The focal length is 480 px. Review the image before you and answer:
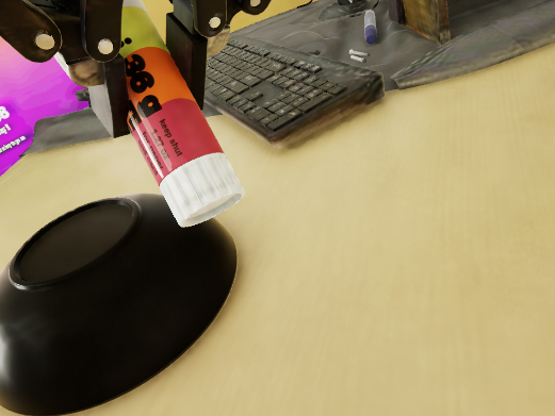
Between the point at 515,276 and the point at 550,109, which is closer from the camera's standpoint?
the point at 515,276

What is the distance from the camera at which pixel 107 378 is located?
11.10 inches

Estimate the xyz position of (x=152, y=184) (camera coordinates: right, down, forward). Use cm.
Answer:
(-13.3, -2.5, 51.8)

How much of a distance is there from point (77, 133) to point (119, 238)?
47.2 cm

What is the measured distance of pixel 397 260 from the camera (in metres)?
0.31

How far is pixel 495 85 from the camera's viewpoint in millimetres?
466

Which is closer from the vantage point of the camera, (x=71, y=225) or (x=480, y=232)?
(x=480, y=232)

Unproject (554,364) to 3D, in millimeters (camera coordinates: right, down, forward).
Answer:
(131, 74, 221)

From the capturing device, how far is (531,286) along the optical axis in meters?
0.26

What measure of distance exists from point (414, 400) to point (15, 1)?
224 millimetres

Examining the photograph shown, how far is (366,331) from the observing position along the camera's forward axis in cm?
27.0

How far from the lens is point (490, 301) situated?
26.1 cm

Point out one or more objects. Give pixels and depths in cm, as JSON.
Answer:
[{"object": "black keyboard", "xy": [245, 85], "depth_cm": 61.6}, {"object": "glue stick", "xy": [166, 101], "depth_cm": 18.4}, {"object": "bowl", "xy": [99, 342], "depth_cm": 28.3}]

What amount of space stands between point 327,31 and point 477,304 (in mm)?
608

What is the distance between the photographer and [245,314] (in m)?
0.31

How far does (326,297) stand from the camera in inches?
11.90

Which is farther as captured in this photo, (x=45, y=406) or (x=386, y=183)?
(x=386, y=183)

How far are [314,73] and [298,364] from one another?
394mm
